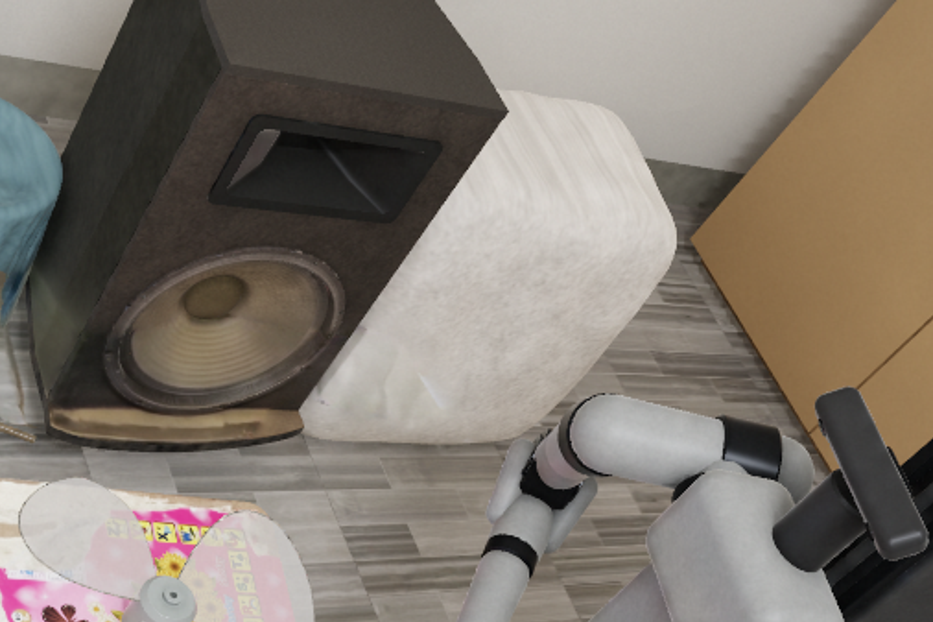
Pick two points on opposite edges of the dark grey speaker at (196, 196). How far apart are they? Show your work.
True size ≈ 50.0 cm
Opposite edges: (70, 138), (387, 285)
Apparent size = √((387 − 70)² + (285 − 138)²) = 349 px
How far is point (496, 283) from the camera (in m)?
2.294
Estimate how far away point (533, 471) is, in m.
1.826
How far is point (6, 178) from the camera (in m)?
2.237
